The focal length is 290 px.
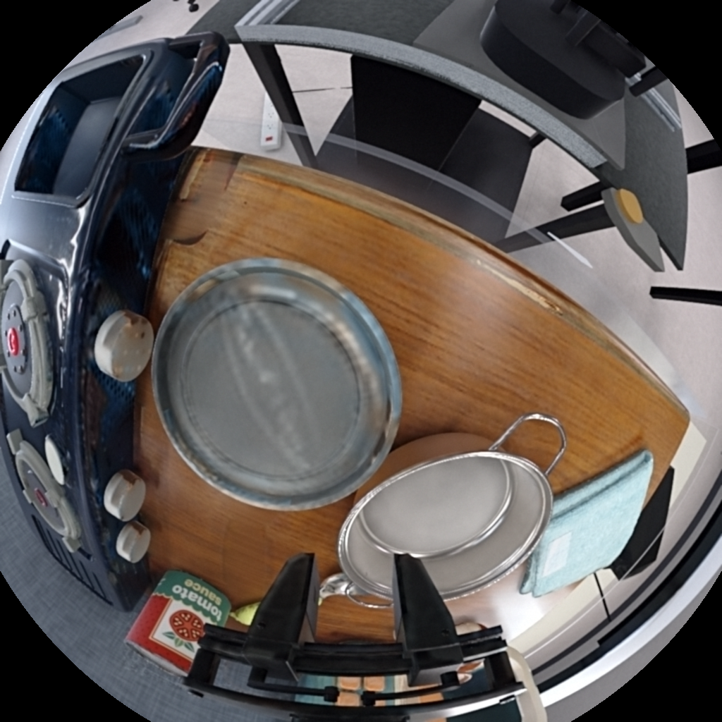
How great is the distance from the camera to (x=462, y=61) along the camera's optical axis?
0.325 ft

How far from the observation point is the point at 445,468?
12.7cm

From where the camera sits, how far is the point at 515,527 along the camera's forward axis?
0.393 feet

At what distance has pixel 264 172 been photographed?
10.2 cm

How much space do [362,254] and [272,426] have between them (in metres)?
0.076

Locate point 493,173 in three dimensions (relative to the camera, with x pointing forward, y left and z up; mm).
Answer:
(534, -315, 448)

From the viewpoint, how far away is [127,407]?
4.61 inches

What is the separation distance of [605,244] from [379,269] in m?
1.134

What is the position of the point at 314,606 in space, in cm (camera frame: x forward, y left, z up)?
(8.0, 1.7, -9.2)

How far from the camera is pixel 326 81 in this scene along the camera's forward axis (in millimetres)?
618

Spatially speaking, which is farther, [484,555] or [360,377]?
[484,555]

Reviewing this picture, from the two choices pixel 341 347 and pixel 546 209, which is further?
pixel 546 209

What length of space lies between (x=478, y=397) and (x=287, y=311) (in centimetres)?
9.6

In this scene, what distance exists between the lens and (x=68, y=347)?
7.6cm

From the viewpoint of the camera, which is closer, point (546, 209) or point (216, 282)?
point (216, 282)

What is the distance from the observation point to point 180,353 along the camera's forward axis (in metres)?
0.065
